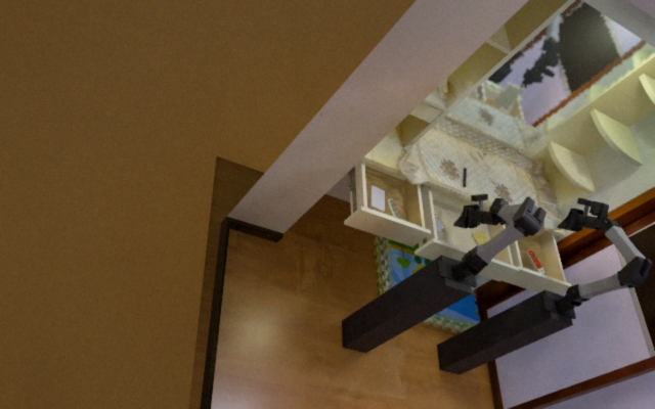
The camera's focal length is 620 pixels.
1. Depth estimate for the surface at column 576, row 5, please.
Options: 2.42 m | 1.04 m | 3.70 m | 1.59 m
2.42 m
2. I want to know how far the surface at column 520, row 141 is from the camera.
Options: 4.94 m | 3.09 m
3.09 m
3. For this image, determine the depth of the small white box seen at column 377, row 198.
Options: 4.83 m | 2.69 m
2.69 m
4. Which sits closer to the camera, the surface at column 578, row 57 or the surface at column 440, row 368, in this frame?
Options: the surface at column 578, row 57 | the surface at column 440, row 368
the surface at column 578, row 57
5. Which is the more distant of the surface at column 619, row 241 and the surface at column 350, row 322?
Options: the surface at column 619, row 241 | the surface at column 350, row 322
the surface at column 350, row 322
